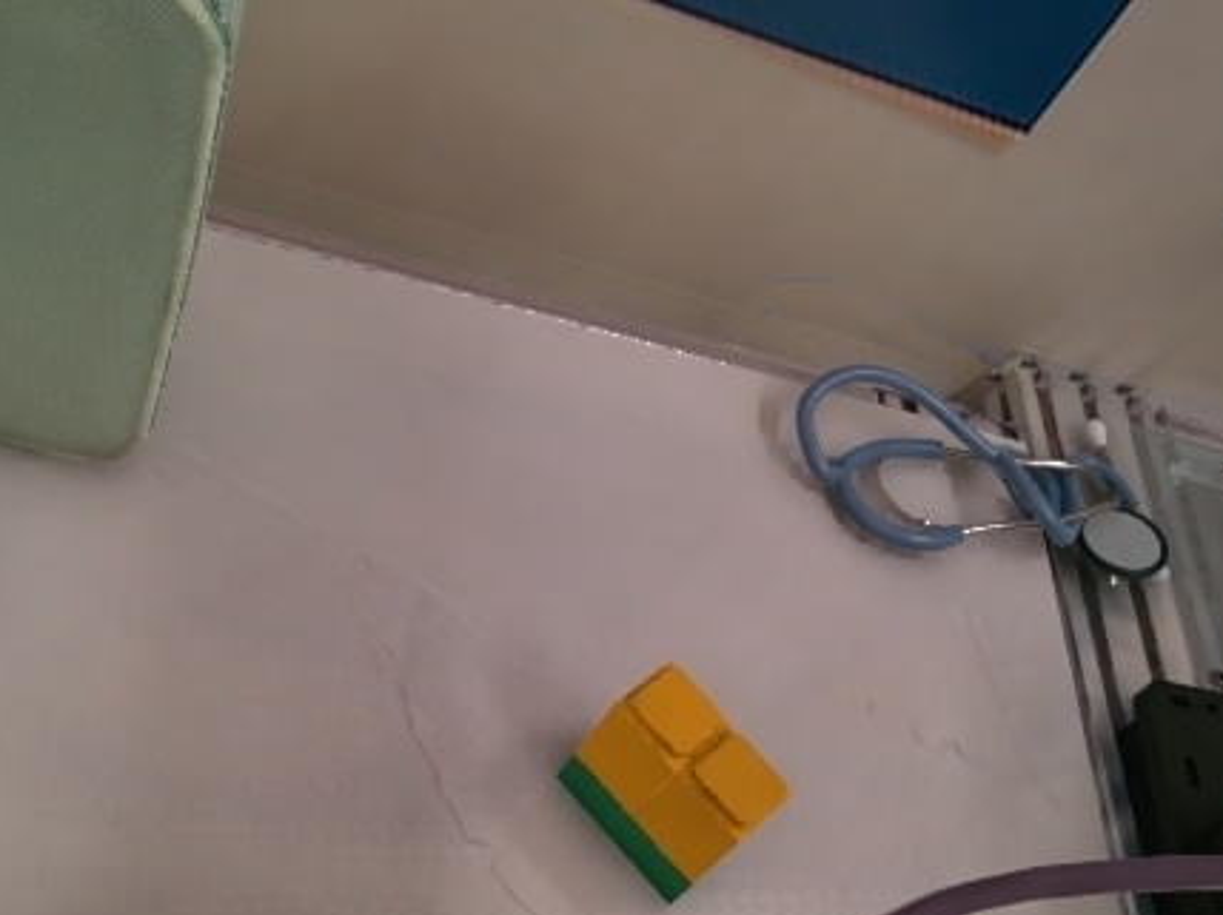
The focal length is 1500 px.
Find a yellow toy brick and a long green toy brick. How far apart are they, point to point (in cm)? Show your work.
Yellow toy brick: at (662, 702), depth ≈ 52.1 cm
Long green toy brick: at (591, 793), depth ≈ 55.3 cm
Difference in the image plane ≈ 4.3 cm
Depth difference = 55.3 − 52.1 = 3.2 cm
Distance = √(difference in the image plane² + depth difference²) = √(4.3² + 3.2²) = 5.4 cm
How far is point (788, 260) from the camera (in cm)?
75.3
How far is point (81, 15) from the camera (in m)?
0.400
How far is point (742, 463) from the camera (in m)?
0.687
